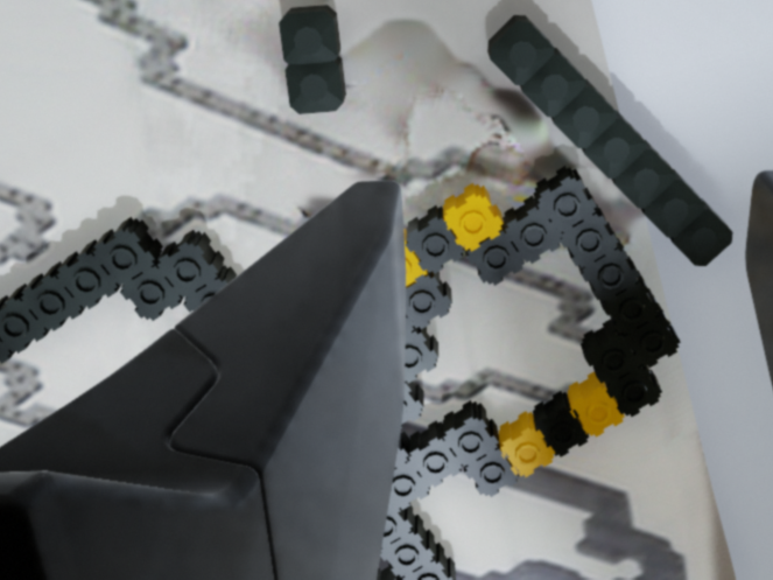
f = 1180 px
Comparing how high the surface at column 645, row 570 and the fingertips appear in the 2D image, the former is lower.
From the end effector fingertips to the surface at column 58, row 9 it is 0.113 m.
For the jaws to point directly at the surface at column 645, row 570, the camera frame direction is down.
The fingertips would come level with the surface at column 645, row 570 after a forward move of 0.067 m.
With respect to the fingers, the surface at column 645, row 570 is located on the right.
